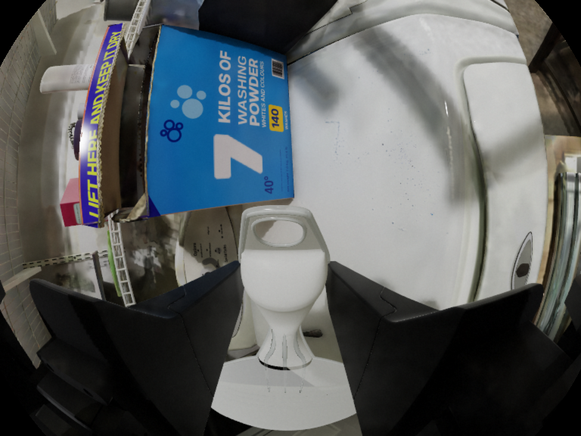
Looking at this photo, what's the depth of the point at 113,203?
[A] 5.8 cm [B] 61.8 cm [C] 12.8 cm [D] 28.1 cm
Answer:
[D]
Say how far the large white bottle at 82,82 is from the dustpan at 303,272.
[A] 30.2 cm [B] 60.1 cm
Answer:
[B]
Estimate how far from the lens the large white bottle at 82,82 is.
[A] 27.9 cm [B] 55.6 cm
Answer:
[A]
